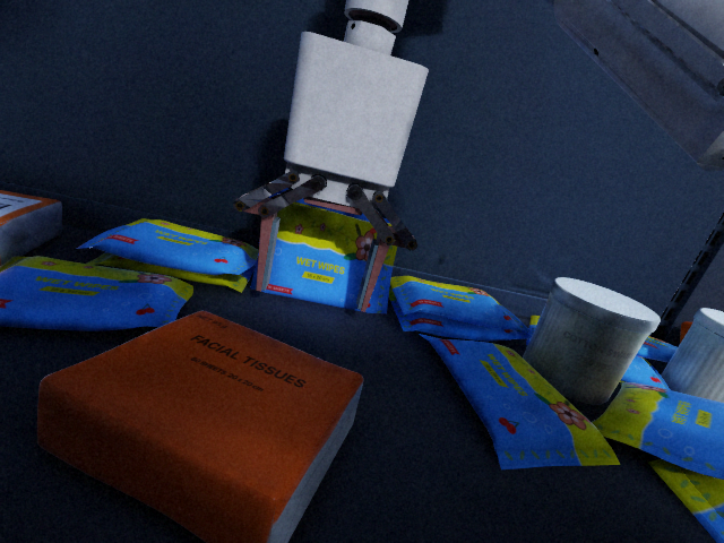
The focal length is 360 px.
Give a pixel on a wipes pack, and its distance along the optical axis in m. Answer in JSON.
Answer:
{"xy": [490, 315], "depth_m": 0.347}

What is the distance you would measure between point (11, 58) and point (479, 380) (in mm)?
479

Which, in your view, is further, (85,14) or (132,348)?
(85,14)

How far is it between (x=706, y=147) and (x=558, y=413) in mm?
186

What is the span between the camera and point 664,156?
0.376 meters

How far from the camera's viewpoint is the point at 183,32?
31.7 centimetres

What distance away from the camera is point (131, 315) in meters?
0.226

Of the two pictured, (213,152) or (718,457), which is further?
(213,152)

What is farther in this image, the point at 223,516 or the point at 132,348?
the point at 132,348

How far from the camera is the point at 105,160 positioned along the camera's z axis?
0.352 meters

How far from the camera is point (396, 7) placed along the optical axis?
22.7cm

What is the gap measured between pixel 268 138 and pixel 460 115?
0.190 meters

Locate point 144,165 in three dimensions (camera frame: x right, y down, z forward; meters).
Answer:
(-0.215, -0.105, 0.355)

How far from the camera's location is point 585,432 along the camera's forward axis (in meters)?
0.234

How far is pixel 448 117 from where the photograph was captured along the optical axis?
352 mm

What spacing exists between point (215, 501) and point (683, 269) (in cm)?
53.3

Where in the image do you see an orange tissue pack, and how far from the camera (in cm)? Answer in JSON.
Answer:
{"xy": [166, 424], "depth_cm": 13.1}

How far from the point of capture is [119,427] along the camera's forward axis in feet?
0.422

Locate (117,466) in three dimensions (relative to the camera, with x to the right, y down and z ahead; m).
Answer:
(-0.091, 0.073, 0.134)
